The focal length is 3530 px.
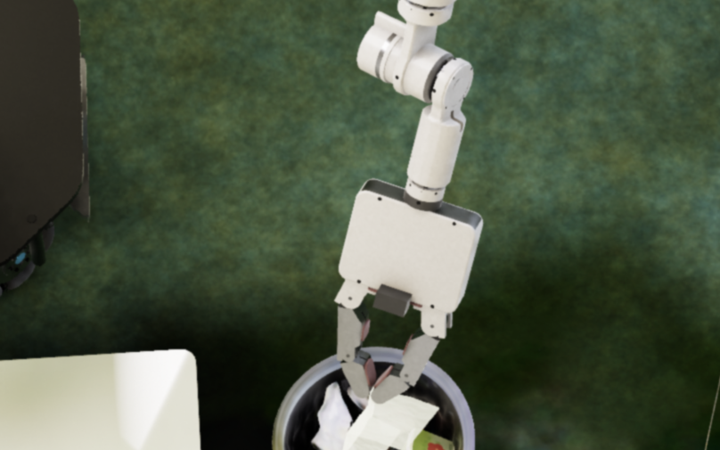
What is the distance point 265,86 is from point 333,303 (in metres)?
0.36

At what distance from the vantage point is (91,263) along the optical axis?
497.5 centimetres

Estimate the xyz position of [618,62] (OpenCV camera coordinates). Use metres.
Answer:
(0.376, -0.235, 5.123)

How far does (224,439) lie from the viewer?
4.85 m

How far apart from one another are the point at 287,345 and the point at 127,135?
0.41 m

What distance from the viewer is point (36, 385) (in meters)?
4.41

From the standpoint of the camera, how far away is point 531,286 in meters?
4.96

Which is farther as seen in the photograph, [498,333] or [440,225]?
[498,333]

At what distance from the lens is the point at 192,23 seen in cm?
515.5

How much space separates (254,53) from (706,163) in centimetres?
67.4

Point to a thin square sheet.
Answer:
[400, 428]

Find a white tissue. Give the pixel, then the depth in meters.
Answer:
[336,435], 4.618 meters

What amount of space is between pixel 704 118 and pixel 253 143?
65.0 centimetres

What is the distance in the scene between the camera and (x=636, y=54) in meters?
5.13

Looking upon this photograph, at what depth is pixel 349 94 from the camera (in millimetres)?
5100

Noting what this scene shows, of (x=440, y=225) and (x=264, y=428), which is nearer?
(x=440, y=225)

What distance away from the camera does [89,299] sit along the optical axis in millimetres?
4949

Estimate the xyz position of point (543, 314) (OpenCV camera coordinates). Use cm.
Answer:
(25.6, 12.5, 493.8)

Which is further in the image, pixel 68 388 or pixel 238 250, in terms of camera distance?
pixel 238 250
